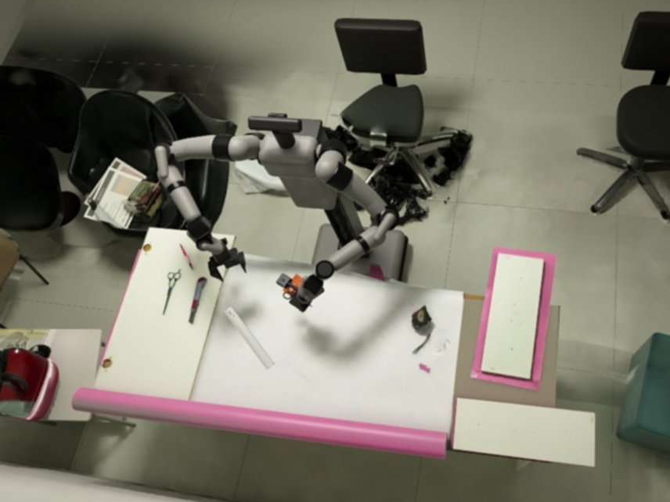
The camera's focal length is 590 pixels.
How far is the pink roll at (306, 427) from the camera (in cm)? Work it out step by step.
True span ≈ 137.1 cm
Endpoints: (72, 397), (446, 445)
Span in the image = √((446 - 72)² + (445 - 397)²) = 377 px
Depth = focal length · true span / span in the image = 590 · 137.1 / 377 = 214.6 cm
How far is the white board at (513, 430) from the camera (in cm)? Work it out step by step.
True span ≈ 46.1 cm
Endpoints: (454, 425), (594, 439)
Span in the image = √((594 - 454)² + (439 - 425)²) = 141 px
Depth = focal length · true span / span in the image = 590 · 46.1 / 141 = 192.9 cm
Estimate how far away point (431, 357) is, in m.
2.15
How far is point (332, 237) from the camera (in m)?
3.15
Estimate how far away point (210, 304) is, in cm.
232.5
